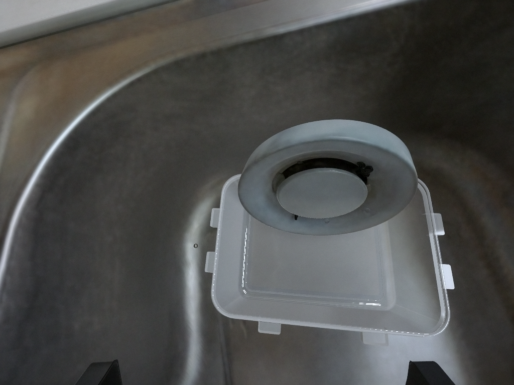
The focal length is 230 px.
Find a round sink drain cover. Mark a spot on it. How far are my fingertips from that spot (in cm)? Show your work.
Where the fingertips would meet: pixel (264, 348), depth ~ 8.1 cm
Round sink drain cover: pixel (374, 168), depth ~ 17.1 cm
Ahead = object depth - fingertip depth = 17.1 - 8.1 = 9.0 cm
Right of the fingertips ~ 8.7 cm
Down from the fingertips ~ -7.4 cm
Straight-line distance = sqrt(ahead**2 + right**2 + down**2) = sqrt(9.0**2 + 8.7**2 + (-7.4)**2) = 14.5 cm
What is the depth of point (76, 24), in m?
0.143
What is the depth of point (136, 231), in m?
0.207
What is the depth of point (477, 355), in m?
0.206
